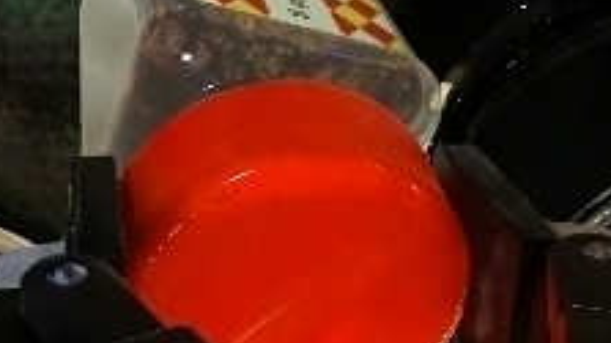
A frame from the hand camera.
1. Depth estimate for the small black pot at [606, 97], please. Reply in plain English.
The distance between the lens and the small black pot at [606, 97] is 0.414 m.
2. Along the viewing direction, how far away is pixel [245, 248]? Reply in plain English.
From the lens, pixel [245, 248] is about 0.147 m away.
3. Determine whether pixel [437, 198] is positioned farther from the camera than pixel [601, 130].
no
4. 0.07 m: is pixel [510, 336] farther than that from the camera?
yes
5. Please give distance of the small black pot at [606, 97] from pixel [601, 130]. Reply in plain English.
The distance of the small black pot at [606, 97] from pixel [601, 130] is about 0.018 m.
6. What distance separates pixel [283, 267] from the camera? Reply in plain English.
Pixel [283, 267] is at a depth of 0.151 m.
